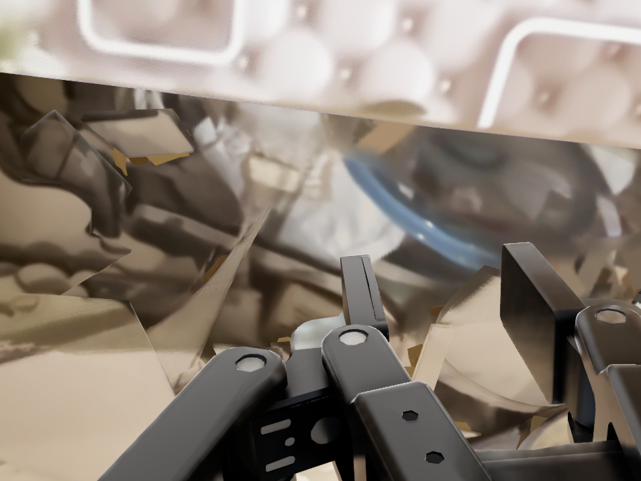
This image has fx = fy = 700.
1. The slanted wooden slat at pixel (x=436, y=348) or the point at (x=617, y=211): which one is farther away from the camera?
point at (x=617, y=211)
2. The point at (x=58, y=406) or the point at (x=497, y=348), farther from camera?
point at (x=497, y=348)
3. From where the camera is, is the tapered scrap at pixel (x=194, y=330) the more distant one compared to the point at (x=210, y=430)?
Yes.
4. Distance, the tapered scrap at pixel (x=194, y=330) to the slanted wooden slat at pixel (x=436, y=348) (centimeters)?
29.7
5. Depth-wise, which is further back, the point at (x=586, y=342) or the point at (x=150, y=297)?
point at (x=150, y=297)
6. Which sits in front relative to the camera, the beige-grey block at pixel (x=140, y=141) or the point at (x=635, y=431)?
point at (x=635, y=431)
